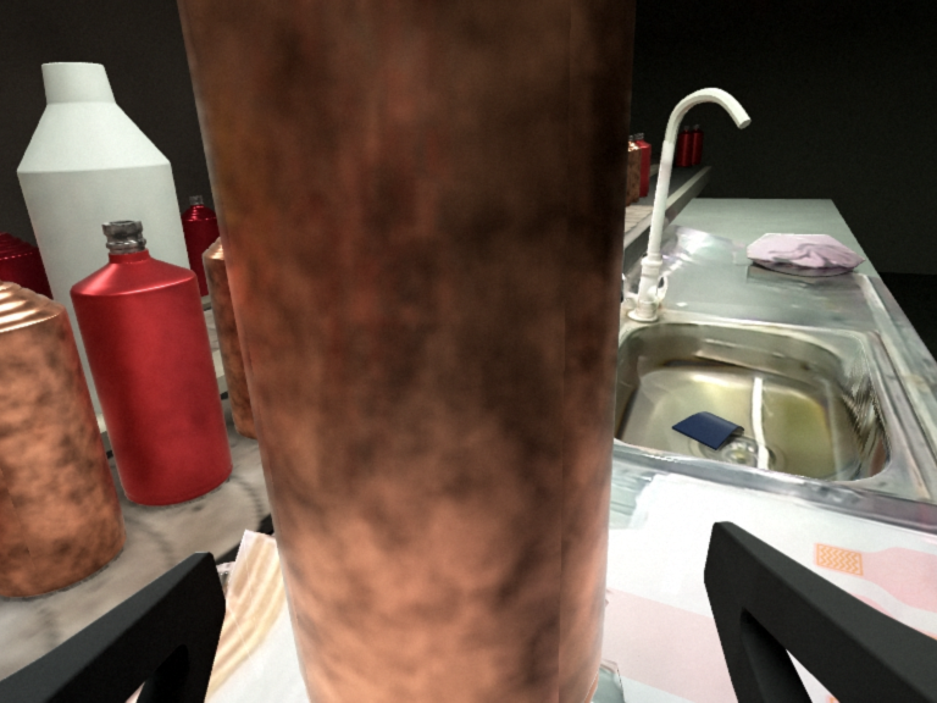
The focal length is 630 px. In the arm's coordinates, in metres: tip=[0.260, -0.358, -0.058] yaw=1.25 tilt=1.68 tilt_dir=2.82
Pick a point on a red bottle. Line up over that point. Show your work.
Red bottle: at (118, 302)
Spot straight below the gripper: (465, 583)
Gap right in the picture ≈ -0.225 m
Gap up in the picture ≈ 0.303 m
Picture right, in the arm's axes = (cos(yaw), sin(yaw)) = (cos(1.25), sin(1.25)) = (0.315, 0.949)
Picture up, in the arm's axes = (-sin(yaw), cos(yaw)) = (-0.949, 0.315)
Move = gap right × picture right + gap up × picture up = -0.225 × (0.315, 0.949) + 0.303 × (-0.949, 0.315) = (-0.358, -0.118) m
Goal = tip + move = (0.260, -0.358) + (-0.358, -0.118) = (-0.098, -0.476) m
Length of the move = √((-0.358)² + (-0.118)²) = 0.377 m
Lined up to begin with (within 0.02 m)? 0.377 ≥ 0.02, so no
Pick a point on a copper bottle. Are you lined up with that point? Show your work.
Copper bottle: at (49, 498)
Spot straight below the gripper: (465, 583)
Gap right in the picture ≈ -0.245 m
Gap up in the picture ≈ 0.222 m
Picture right, in the arm's axes = (cos(yaw), sin(yaw)) = (cos(1.25), sin(1.25)) = (0.315, 0.949)
Picture up, in the arm's axes = (-sin(yaw), cos(yaw)) = (-0.949, 0.315)
Move = gap right × picture right + gap up × picture up = -0.245 × (0.315, 0.949) + 0.222 × (-0.949, 0.315) = (-0.288, -0.163) m
Goal = tip + move = (0.260, -0.358) + (-0.288, -0.163) = (-0.028, -0.521) m
Length of the move = √((-0.288)² + (-0.163)²) = 0.331 m
Lined up (within 0.02 m)? 0.331 ≥ 0.02, so no
